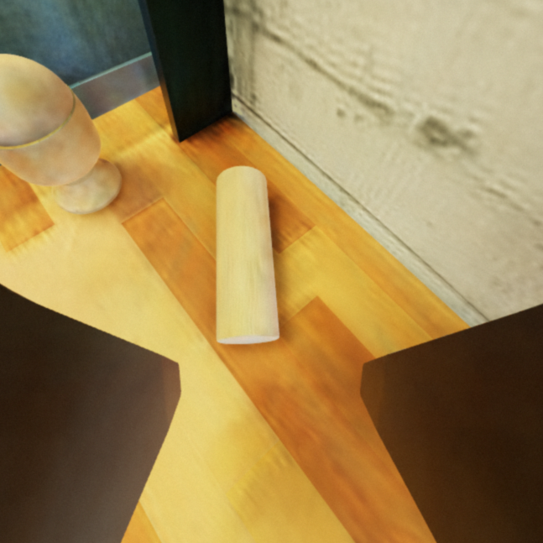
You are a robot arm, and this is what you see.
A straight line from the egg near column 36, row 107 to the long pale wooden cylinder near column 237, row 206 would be 4 in long.
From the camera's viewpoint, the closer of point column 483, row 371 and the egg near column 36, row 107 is point column 483, row 371.
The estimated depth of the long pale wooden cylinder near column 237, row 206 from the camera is 6 in.
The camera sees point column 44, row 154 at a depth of 5 in.
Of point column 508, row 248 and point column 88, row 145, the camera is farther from point column 88, row 145.
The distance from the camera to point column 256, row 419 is 5 in.
